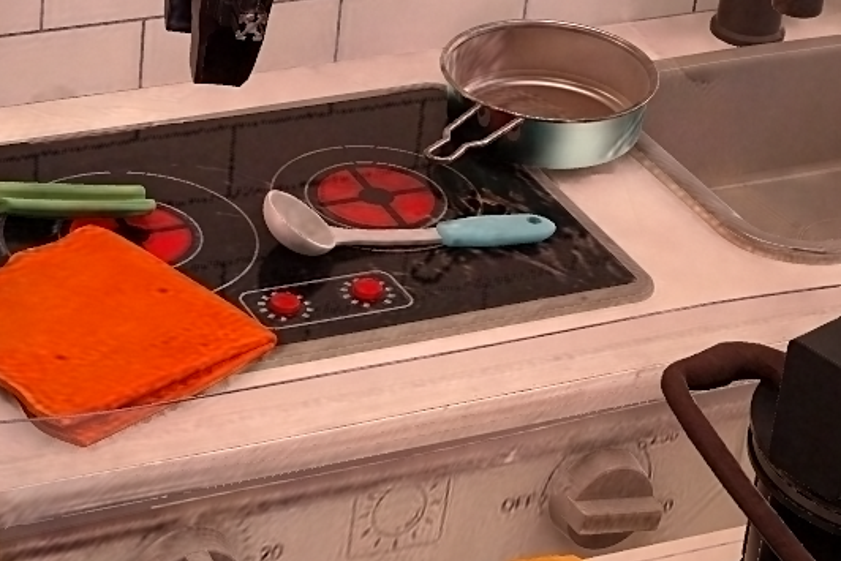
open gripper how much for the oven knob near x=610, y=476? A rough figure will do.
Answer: About 4 centimeters.
